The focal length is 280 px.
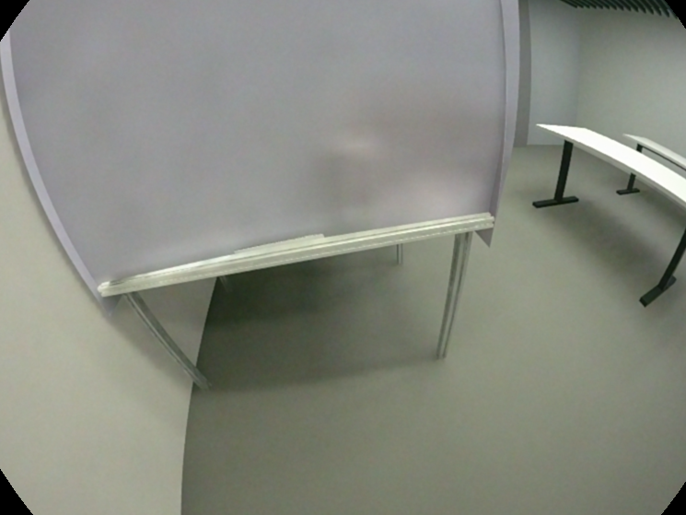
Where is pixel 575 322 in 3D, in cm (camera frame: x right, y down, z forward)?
(124.2, 35.3, 110.8)

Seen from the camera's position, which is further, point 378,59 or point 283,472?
point 283,472

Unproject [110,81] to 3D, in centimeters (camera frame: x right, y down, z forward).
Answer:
(-49.5, -37.1, 36.6)

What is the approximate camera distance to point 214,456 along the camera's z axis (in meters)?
0.869

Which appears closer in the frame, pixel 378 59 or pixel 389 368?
pixel 378 59

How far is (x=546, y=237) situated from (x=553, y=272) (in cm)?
42.1

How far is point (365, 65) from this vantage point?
44.5cm

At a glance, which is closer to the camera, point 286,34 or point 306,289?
point 286,34

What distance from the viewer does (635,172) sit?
931 millimetres

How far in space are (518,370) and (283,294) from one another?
1.324 metres

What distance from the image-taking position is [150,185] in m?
0.528

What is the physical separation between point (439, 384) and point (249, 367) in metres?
0.879

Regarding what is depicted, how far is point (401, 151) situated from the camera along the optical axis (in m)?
0.558

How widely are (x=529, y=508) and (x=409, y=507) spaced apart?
0.446 metres

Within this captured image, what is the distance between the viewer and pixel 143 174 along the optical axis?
1.669 feet

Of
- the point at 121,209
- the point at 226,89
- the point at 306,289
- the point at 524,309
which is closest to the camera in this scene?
the point at 226,89

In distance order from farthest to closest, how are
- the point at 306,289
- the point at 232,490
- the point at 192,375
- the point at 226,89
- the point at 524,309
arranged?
the point at 306,289
the point at 524,309
the point at 192,375
the point at 232,490
the point at 226,89

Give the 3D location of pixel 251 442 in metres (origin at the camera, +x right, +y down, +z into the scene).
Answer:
(-0.371, 0.749, 0.926)

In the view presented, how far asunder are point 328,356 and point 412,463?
61.8 centimetres

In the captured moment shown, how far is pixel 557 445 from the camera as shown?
0.688m

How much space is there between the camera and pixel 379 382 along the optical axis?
1.104m

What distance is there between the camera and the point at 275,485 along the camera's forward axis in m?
0.776

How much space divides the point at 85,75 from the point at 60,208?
379 millimetres
